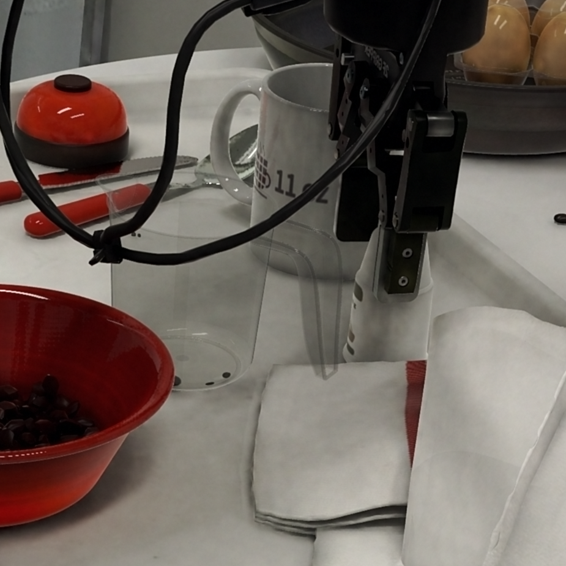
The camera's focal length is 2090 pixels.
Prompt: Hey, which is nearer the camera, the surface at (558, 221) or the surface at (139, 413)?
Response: The surface at (139, 413).

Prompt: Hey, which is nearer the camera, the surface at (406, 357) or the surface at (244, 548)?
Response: The surface at (244, 548).

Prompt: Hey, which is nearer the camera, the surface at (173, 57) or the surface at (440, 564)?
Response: The surface at (440, 564).

